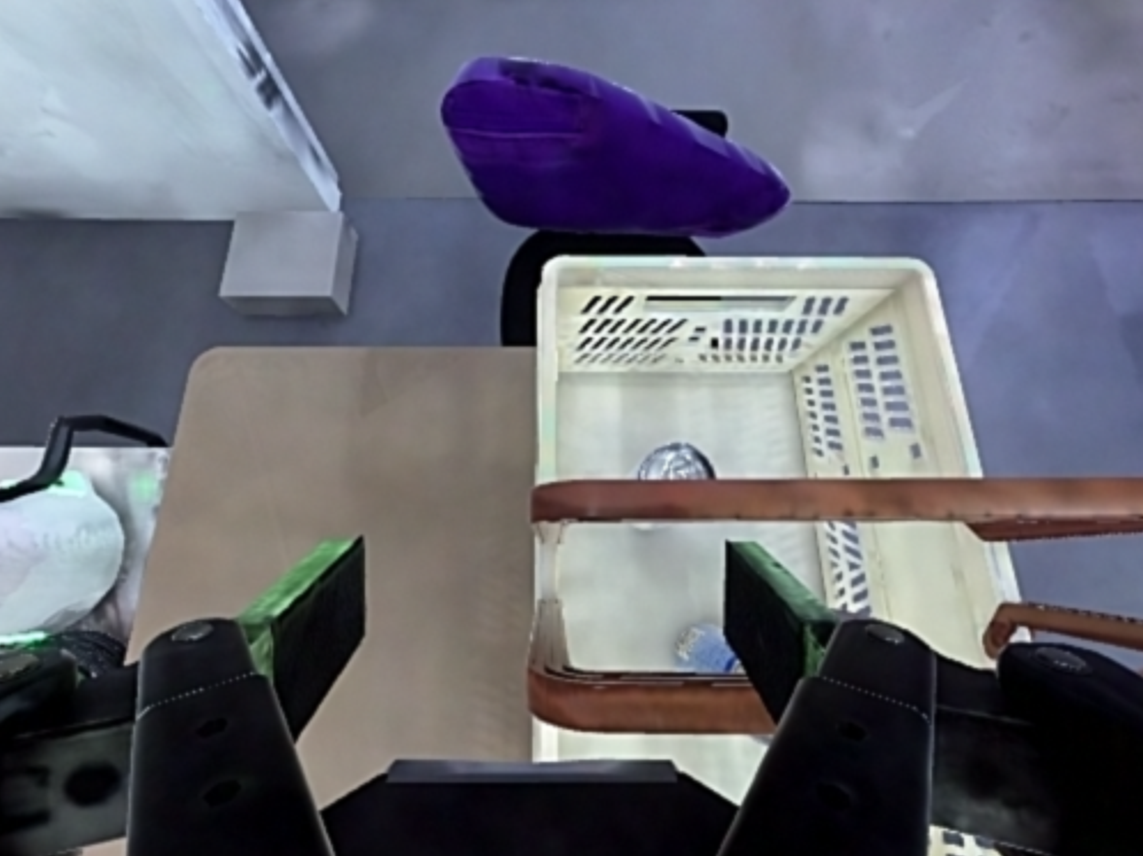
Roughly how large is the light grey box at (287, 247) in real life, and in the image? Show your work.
Physical span ≈ 28.8 cm
Opposite edges: (286, 314), (289, 211)
Span in the image = √((289 − 286)² + (314 − 211)²) = 103 px
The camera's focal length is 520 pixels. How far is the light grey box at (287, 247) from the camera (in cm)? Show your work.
Depth = focal length × physical span ÷ span in the image = 520 × 28.8 ÷ 103 = 145.4 cm
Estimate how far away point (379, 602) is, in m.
0.452
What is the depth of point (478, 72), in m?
0.719
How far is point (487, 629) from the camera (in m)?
0.446
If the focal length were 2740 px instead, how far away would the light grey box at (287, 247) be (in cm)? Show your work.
Depth = focal length × physical span ÷ span in the image = 2740 × 28.8 ÷ 103 = 766.1 cm
